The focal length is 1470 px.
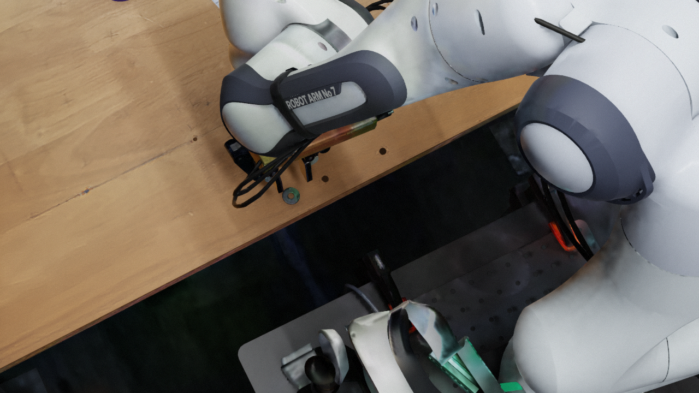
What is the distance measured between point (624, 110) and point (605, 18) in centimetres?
9.1

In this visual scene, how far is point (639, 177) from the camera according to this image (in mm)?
1121

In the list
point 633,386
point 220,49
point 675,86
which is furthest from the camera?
point 220,49

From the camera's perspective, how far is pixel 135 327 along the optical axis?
8.461 ft

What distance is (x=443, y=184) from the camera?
2.71 m

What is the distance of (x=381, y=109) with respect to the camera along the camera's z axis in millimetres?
1290

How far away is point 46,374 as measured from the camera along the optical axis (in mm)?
2541

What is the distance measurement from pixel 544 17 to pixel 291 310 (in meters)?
1.53

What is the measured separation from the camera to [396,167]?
1816 mm

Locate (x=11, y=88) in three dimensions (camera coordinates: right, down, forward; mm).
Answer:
(-409, -131, 1774)

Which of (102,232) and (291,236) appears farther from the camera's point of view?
(291,236)

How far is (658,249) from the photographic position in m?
1.20

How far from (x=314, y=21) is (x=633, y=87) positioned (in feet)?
1.38

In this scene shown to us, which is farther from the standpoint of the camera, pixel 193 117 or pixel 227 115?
pixel 193 117

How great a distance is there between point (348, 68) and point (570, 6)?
0.22m

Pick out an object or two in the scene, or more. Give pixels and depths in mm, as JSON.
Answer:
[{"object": "white curved shell", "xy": [394, 350], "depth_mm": 1558}]

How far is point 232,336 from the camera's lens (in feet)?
8.51

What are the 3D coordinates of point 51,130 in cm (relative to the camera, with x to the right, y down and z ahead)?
(-35.9, -8.0, 176.7)
